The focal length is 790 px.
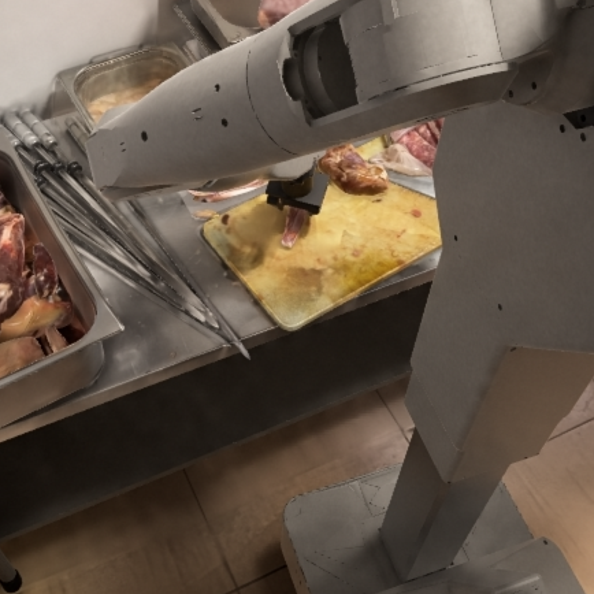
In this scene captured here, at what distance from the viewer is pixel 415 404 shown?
123.8cm

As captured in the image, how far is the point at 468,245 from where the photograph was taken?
90.7 centimetres

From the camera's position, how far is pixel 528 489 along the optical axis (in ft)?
6.799

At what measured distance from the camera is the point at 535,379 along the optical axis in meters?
1.002

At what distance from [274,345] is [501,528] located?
69.6 cm

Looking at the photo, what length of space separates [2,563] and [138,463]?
37.7cm

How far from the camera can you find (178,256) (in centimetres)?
146.7

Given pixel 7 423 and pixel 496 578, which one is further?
pixel 496 578

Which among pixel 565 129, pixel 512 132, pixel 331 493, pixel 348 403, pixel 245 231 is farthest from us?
pixel 348 403

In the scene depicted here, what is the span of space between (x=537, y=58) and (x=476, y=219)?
29.1 cm

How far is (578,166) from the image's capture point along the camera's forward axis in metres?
0.681

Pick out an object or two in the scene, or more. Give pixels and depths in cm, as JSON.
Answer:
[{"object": "metal skewer", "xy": [33, 123], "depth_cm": 163.1}, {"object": "yellow cutting board", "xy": [312, 288], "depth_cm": 141.5}]

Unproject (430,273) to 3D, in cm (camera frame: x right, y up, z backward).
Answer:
(24.5, 4.4, -147.7)

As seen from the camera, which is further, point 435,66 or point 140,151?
point 140,151

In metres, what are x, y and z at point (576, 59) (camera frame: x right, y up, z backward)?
(0.201, 0.171, -0.583)

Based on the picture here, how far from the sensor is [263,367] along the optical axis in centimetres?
200.2

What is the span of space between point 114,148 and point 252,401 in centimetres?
119.4

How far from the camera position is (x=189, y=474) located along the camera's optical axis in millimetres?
2053
